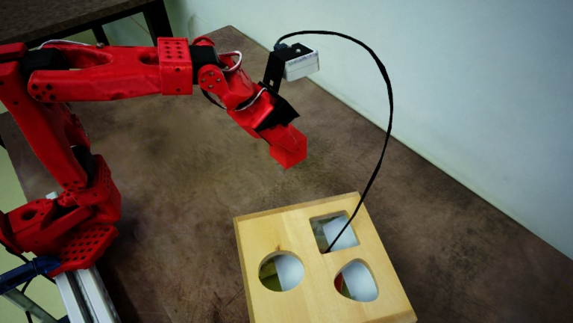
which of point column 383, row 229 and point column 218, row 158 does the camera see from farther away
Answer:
point column 218, row 158
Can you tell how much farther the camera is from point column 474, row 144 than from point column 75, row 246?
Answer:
9.7 cm
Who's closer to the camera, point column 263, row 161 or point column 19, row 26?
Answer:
point column 263, row 161
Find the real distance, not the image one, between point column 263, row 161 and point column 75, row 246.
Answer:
29.3 cm
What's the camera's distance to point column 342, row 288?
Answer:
45.7 cm
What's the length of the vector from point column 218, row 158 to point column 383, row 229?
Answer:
29.0 cm
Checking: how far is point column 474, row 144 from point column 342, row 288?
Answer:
29.4 cm
